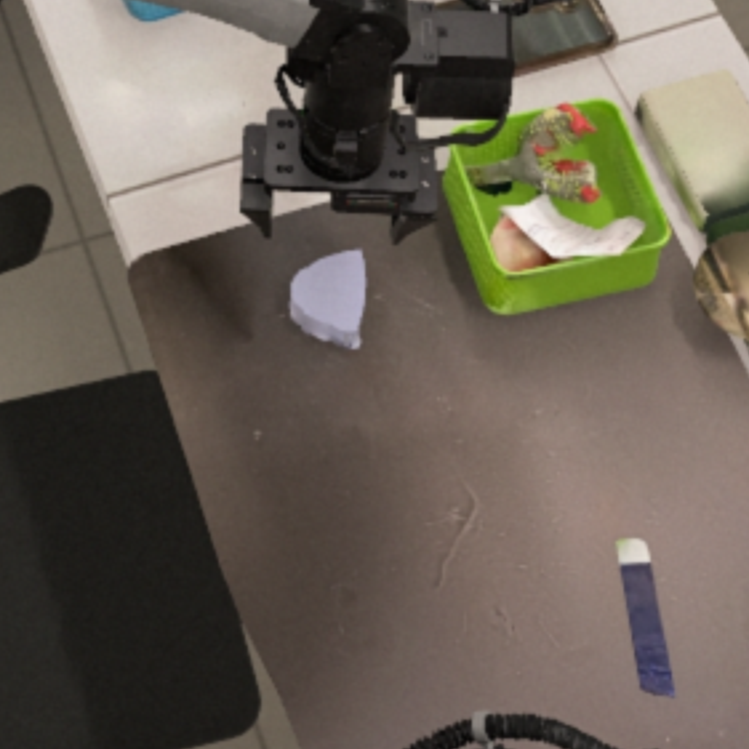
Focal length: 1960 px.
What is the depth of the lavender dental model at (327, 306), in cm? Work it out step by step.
Physical span ≈ 6.4 cm
Edge pixels: (327, 256), (327, 341)
Span in pixels = 341 - 256 = 85 px
Distance from the camera = focal length × physical span / span in pixels = 1960 × 6.4 / 85 = 147.6 cm
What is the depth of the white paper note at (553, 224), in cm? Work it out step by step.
Physical span ≈ 9.6 cm
Edge pixels: (499, 209), (625, 245)
Span in pixels = √((625 - 499)² + (245 - 209)²) = 131 px
Distance from the camera = focal length × physical span / span in pixels = 1960 × 9.6 / 131 = 143.6 cm
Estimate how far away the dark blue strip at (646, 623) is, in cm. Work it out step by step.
Physical span ≈ 11.1 cm
Edge pixels: (632, 538), (658, 695)
Span in pixels = √((658 - 632)² + (695 - 538)²) = 159 px
Distance from the camera = focal length × physical span / span in pixels = 1960 × 11.1 / 159 = 136.8 cm
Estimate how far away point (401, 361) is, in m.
1.44
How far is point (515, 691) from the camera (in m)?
1.31
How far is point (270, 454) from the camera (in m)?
1.40
